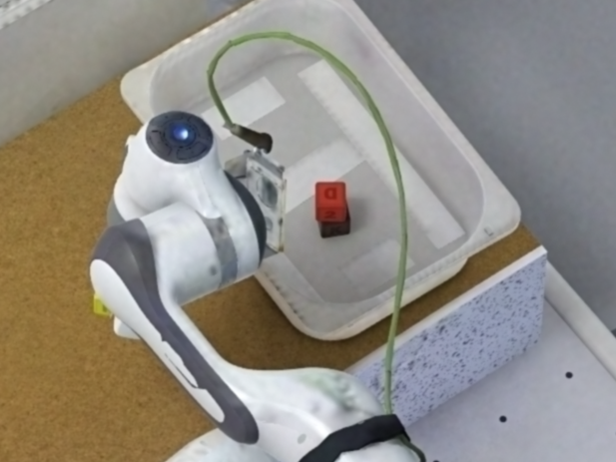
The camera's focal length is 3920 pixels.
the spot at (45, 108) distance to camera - 4.52 meters
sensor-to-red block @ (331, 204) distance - 4.40 meters
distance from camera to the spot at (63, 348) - 4.39 meters
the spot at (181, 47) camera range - 4.48 meters
